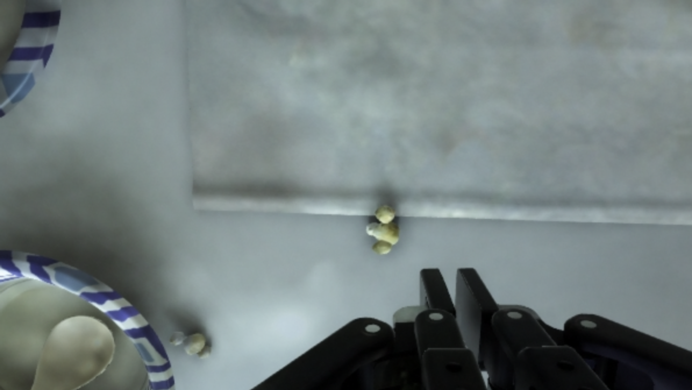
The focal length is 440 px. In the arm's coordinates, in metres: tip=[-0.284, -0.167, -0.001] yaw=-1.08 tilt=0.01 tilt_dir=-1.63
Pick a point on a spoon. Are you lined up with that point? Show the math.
Spoon: at (83, 356)
Spot straight below the gripper: (419, 226)
Gap right in the image ~ -0.201 m
Gap up in the image ~ -0.075 m
Image right, in the arm's axes = (cos(yaw), sin(yaw)) = (cos(-1.08), sin(-1.08)) = (0.471, -0.882)
Image up, in the arm's axes = (-sin(yaw), cos(yaw)) = (0.882, 0.471)
Move = gap right * image right + gap up * image up = -0.201 * (0.471, -0.882) + (-0.075) * (0.882, 0.471) = (-0.161, 0.142) m
Goal = tip + move = (-0.284, -0.167) + (-0.161, 0.142) = (-0.445, -0.025) m
Distance to move = sqrt((-0.161)**2 + 0.142**2) = 0.215 m
Lined up (within 0.02 m)? 0.215 >= 0.02, so no
